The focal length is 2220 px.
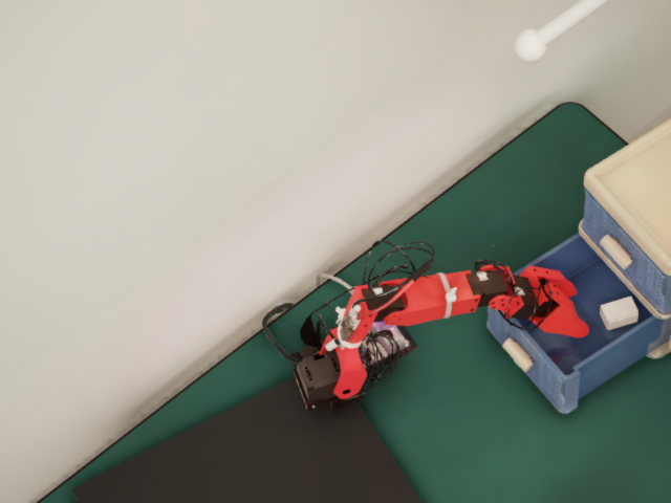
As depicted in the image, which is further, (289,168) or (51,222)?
(289,168)

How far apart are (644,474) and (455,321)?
9.29 inches

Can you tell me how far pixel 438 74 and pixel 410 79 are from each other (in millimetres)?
43

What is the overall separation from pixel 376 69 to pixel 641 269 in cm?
30.1

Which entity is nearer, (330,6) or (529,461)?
(330,6)

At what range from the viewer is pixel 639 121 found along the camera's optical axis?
245.9 centimetres

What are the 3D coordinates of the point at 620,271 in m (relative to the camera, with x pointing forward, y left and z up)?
(2.048, -0.263, -0.019)

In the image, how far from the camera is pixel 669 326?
2.066 meters

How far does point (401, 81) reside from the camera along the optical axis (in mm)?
2018

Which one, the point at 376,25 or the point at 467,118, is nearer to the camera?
the point at 376,25

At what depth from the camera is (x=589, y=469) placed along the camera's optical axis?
6.672 feet

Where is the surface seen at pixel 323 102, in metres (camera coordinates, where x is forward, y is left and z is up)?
(1.945, 0.011, 0.131)

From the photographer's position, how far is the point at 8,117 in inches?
64.45

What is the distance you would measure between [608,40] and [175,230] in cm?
58.0

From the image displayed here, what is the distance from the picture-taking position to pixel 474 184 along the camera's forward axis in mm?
2206

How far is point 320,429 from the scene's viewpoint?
80.74 inches

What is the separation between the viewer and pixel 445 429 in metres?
2.062

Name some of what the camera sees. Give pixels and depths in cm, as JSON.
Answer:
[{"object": "white block", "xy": [625, 310], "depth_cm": 209.1}]
